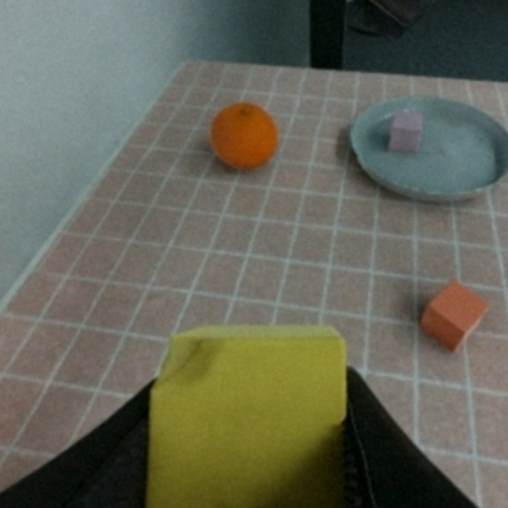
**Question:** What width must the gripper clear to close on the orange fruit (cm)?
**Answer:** 7.2cm, roughly.

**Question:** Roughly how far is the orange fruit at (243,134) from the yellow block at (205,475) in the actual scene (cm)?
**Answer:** I get 38.2cm.

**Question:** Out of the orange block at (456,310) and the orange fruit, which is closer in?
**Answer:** The closer one is the orange block.

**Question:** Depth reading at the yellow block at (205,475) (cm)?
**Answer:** 6.8cm or so.

